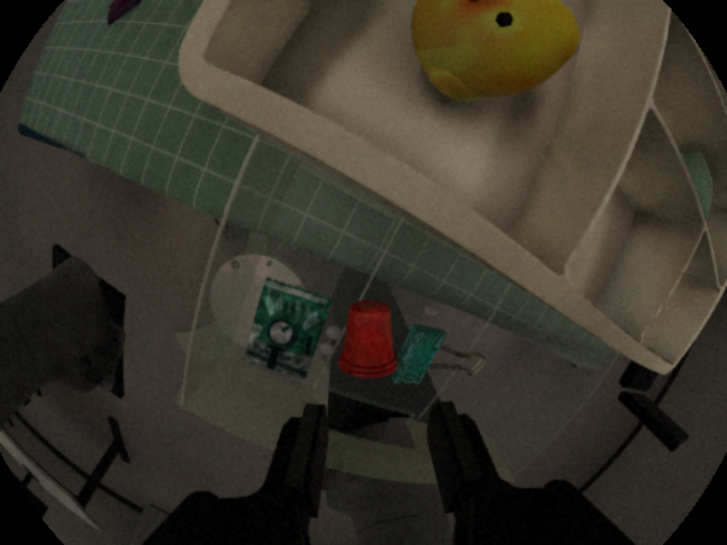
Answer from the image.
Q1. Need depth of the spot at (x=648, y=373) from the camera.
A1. Approx. 29.9 inches.

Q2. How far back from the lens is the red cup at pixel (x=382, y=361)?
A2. Approx. 4.9 inches.

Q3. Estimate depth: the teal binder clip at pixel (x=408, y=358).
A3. Approx. 5.6 inches.

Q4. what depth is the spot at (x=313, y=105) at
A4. Approx. 2.4 inches.

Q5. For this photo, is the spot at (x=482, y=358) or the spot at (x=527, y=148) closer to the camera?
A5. The spot at (x=527, y=148).

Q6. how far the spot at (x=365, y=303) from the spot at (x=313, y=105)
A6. Approx. 3.7 inches.

